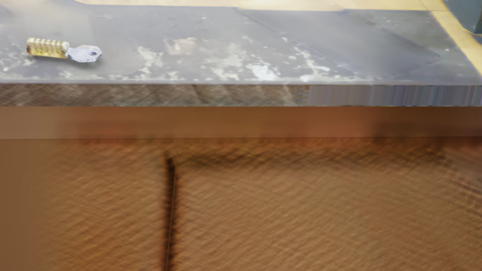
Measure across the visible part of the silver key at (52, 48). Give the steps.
True size ≈ 5.4 cm
Opposite edges: (26, 45), (101, 56)
Size in the image = √((101 - 26)² + (56 - 45)²) = 76 px
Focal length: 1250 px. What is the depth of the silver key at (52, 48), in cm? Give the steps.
Distance from the camera = focal length × true size / size in the image = 1250 × 5.4 / 76 = 88.8 cm
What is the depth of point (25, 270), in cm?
95.2
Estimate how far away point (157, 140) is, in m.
0.918
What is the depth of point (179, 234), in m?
0.965
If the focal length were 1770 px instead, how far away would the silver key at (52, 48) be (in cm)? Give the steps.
Distance from the camera = focal length × true size / size in the image = 1770 × 5.4 / 76 = 125.8 cm
